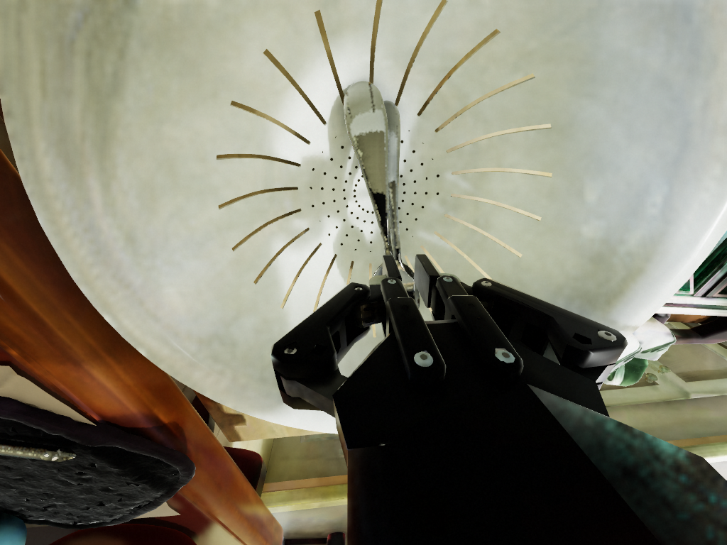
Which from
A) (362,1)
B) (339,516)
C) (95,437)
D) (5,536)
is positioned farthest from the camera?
(339,516)

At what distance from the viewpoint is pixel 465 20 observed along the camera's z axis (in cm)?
11.5

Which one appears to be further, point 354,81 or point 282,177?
point 282,177

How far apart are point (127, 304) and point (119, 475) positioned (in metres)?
0.142

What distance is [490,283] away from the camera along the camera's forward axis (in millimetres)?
123

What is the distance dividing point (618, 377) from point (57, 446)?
599 millimetres

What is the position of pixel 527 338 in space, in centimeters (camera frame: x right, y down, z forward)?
(7.8, 3.2, 11.5)

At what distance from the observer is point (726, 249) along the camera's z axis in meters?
0.356

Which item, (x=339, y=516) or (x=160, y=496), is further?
(x=339, y=516)

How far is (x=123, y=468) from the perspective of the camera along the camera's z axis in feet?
0.500

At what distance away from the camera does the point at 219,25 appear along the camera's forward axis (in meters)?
0.082

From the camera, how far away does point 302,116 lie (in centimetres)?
17.3

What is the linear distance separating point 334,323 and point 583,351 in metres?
0.091

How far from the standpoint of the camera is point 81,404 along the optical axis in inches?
5.19

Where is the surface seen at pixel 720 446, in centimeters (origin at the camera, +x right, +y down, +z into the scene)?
(105.7, 51.5, 71.1)

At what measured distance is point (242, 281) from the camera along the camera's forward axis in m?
0.165

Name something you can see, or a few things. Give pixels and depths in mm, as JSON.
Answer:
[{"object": "utensil", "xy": [361, 95], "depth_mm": 164}]

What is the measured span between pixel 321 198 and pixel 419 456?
0.699 ft
